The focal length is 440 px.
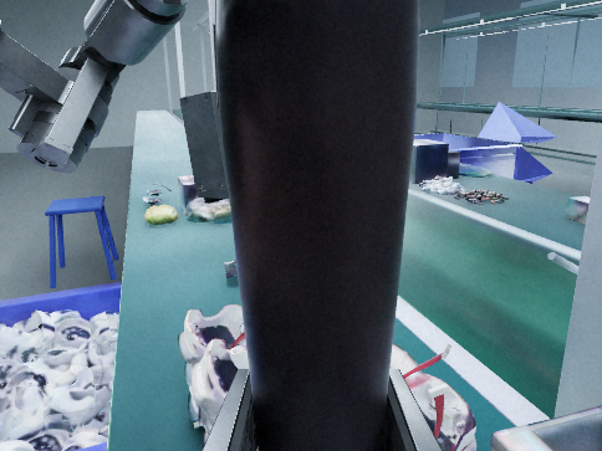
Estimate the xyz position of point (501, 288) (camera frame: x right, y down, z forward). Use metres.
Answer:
(0.350, 0.110, 0.768)

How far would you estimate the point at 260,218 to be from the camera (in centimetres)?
8.8

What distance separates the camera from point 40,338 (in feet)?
3.024

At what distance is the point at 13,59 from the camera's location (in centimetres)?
45.7

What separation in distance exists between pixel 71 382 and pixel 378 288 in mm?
878

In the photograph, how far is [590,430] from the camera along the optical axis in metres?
0.287

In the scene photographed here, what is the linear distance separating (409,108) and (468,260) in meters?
0.863

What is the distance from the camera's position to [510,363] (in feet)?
1.903

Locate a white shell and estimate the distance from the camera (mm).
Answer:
(26, 327), 943 mm

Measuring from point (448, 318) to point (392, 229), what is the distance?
0.650m

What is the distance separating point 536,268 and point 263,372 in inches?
33.80

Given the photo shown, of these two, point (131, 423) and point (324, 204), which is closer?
point (324, 204)

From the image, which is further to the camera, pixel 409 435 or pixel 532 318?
pixel 532 318

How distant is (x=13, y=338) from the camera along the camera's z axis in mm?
891

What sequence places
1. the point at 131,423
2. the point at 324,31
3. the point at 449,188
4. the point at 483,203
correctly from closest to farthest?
the point at 324,31 → the point at 131,423 → the point at 483,203 → the point at 449,188

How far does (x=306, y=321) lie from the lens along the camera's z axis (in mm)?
93

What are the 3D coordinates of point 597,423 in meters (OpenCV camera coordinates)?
(0.191, 0.126, 0.287)

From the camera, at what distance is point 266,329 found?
9.9 centimetres
